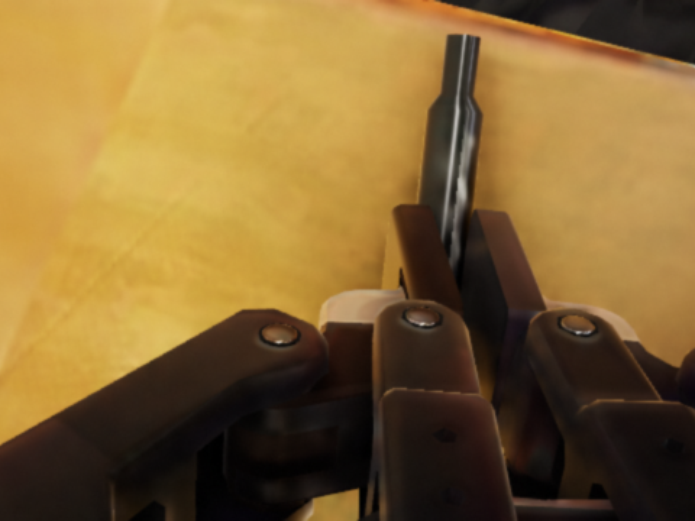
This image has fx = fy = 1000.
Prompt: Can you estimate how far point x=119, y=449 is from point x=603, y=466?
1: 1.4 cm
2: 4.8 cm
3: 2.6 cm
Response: 2: 4.8 cm

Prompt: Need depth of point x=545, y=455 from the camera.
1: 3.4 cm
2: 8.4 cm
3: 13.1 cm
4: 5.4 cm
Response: 3: 13.1 cm

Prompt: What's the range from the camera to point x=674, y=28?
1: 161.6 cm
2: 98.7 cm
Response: 2: 98.7 cm

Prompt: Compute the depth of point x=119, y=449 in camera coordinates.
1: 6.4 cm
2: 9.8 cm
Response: 2: 9.8 cm

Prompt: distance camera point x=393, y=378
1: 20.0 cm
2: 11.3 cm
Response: 2: 11.3 cm

